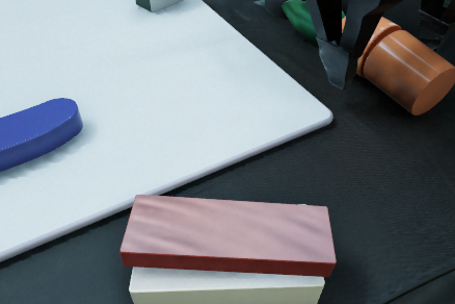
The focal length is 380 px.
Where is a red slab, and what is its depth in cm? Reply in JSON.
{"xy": [221, 229], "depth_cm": 13.9}
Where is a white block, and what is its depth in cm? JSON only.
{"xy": [264, 293], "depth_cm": 13.8}
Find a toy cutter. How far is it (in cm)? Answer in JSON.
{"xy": [1, 149], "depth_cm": 18.0}
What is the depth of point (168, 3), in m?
0.320
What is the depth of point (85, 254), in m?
0.164
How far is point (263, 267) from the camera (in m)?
0.135
